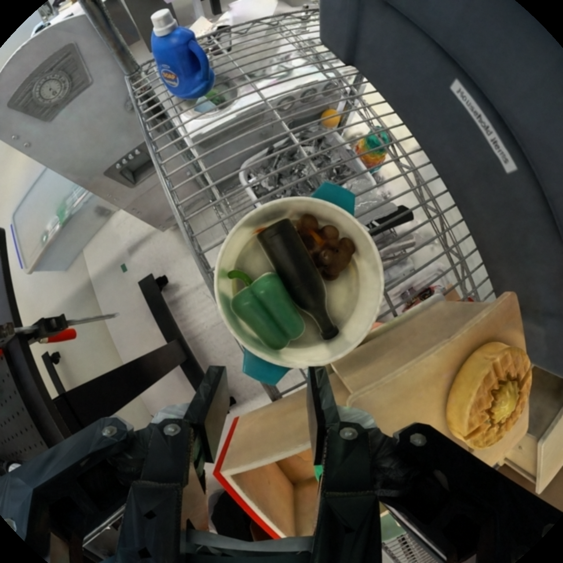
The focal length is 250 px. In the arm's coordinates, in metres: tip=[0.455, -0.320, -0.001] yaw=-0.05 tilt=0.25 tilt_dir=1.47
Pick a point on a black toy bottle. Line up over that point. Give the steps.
Black toy bottle: pixel (281, 252)
Going straight down, the gripper lands at: (272, 344)
Gap right in the image ≈ 0.006 m
Gap up in the image ≈ 0.072 m
Image right, in the arm's axes = (cos(yaw), sin(yaw)) = (cos(-0.05), sin(-0.05)) = (0.999, -0.050)
Image up, in the arm's axes = (-sin(yaw), cos(yaw)) = (0.050, 0.999)
Move = gap right * image right + gap up * image up = 0.006 * (0.999, -0.050) + 0.072 * (0.050, 0.999) = (0.010, 0.072) m
Goal = tip + move = (0.455, -0.320) + (0.010, 0.072) = (0.465, -0.248) m
Length of the move = sqrt(0.010^2 + 0.072^2) = 0.073 m
Lined up before moving (within 0.02 m)? 0.073 >= 0.02, so no
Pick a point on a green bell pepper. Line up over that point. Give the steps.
Green bell pepper: pixel (255, 299)
Going straight down, the gripper lands at: (272, 344)
Gap right in the image ≈ -0.012 m
Gap up in the image ≈ 0.035 m
Image right, in the arm's axes = (cos(yaw), sin(yaw)) = (cos(-0.05), sin(-0.05)) = (0.999, -0.050)
Image up, in the arm's axes = (-sin(yaw), cos(yaw)) = (0.050, 0.999)
Move = gap right * image right + gap up * image up = -0.012 * (0.999, -0.050) + 0.035 * (0.050, 0.999) = (-0.010, 0.036) m
Goal = tip + move = (0.455, -0.320) + (-0.010, 0.036) = (0.445, -0.284) m
Length of the move = sqrt((-0.010)^2 + 0.036^2) = 0.037 m
Lined up before moving (within 0.02 m)? 0.037 >= 0.02, so no
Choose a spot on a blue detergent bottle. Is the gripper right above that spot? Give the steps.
Blue detergent bottle: pixel (182, 59)
Going straight down, the gripper lands at: (272, 344)
Gap right in the image ≈ -0.096 m
Gap up in the image ≈ 0.276 m
Image right, in the arm's axes = (cos(yaw), sin(yaw)) = (cos(-0.05), sin(-0.05)) = (0.999, -0.050)
Image up, in the arm's axes = (-sin(yaw), cos(yaw)) = (0.050, 0.999)
Move = gap right * image right + gap up * image up = -0.096 * (0.999, -0.050) + 0.276 * (0.050, 0.999) = (-0.082, 0.281) m
Goal = tip + move = (0.455, -0.320) + (-0.082, 0.281) = (0.373, -0.039) m
Length of the move = sqrt((-0.082)^2 + 0.281^2) = 0.293 m
Lined up (within 0.02 m)? 0.293 >= 0.02, so no
